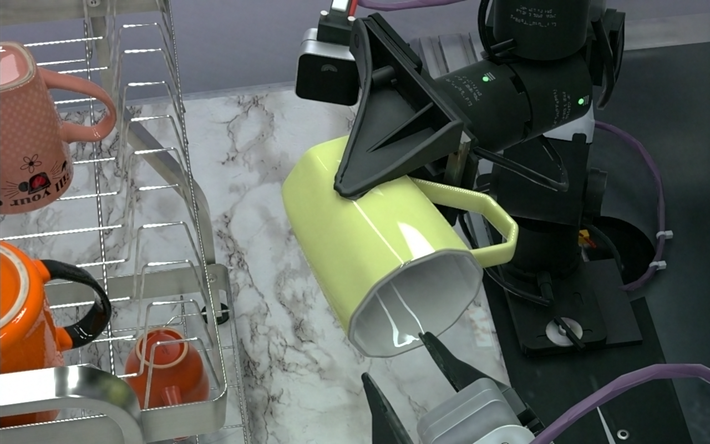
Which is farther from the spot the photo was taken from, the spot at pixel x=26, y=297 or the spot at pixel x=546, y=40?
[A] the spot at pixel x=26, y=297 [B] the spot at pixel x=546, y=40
B
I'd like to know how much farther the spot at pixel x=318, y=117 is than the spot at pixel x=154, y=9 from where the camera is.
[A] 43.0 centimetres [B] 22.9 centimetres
A
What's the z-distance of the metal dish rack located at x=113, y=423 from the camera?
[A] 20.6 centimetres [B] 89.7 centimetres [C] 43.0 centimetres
B
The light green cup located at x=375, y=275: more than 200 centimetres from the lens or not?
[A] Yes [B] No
B
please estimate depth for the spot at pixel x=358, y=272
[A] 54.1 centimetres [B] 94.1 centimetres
B
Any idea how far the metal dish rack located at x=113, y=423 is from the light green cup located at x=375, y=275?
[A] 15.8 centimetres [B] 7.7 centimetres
A
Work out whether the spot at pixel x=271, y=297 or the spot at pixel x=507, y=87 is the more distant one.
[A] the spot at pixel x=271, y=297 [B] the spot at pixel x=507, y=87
A
